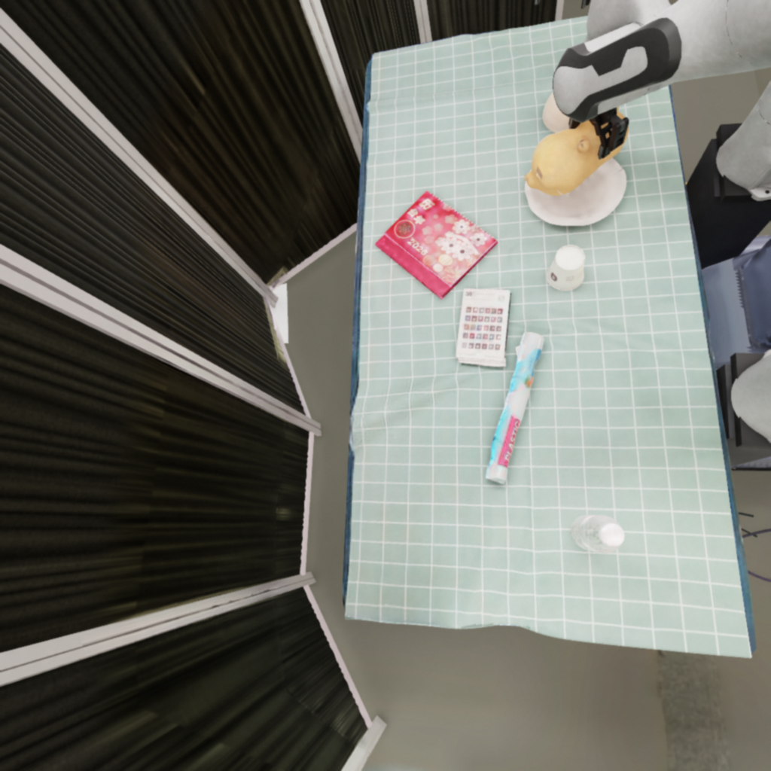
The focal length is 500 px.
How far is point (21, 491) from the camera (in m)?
0.700
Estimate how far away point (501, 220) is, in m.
1.109
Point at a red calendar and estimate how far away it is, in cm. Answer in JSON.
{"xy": [437, 233], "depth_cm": 112.2}
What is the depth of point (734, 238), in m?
1.150
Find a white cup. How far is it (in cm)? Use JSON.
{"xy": [564, 261], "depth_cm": 97.8}
